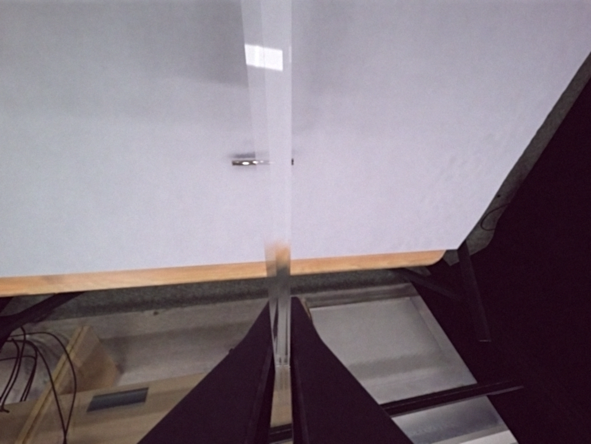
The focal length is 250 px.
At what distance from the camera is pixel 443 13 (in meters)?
0.252

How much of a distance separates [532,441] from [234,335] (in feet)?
4.806

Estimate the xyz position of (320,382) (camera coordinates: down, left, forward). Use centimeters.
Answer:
(3.4, -0.5, 5.3)

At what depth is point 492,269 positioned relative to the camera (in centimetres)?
147.4

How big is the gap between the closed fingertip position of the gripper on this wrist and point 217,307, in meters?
1.495

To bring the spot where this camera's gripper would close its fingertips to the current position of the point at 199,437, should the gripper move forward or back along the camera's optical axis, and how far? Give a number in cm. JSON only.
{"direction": "back", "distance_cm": 6.7}

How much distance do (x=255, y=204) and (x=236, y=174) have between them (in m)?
0.050

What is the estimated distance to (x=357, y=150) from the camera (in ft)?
1.062

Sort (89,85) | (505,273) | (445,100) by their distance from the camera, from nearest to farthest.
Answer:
(89,85), (445,100), (505,273)

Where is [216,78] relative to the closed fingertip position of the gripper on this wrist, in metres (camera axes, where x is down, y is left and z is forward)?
(-0.177, 0.074, 0.140)

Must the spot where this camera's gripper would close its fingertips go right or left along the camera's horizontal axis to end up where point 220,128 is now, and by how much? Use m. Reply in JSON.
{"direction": "left", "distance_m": 0.077}

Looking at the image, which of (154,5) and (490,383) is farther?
(490,383)

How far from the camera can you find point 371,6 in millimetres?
237

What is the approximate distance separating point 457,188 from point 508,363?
42.61 inches

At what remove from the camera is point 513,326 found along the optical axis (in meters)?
1.238

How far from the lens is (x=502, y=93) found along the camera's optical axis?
0.317 m

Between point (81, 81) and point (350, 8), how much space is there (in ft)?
0.842

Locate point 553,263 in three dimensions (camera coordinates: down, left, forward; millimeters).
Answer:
(197, -1215, 1180)

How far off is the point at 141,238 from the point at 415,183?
1.306ft

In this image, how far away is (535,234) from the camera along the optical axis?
4.095ft

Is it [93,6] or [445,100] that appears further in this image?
[445,100]

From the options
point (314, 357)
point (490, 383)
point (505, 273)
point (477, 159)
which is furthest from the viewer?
point (505, 273)

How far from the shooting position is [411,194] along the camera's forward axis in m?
0.388

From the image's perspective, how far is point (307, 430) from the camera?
4.2 centimetres

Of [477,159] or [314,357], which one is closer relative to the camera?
[314,357]

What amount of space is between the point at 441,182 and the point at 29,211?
0.541 m

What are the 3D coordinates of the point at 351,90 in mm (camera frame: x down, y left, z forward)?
(-146, -63, 278)
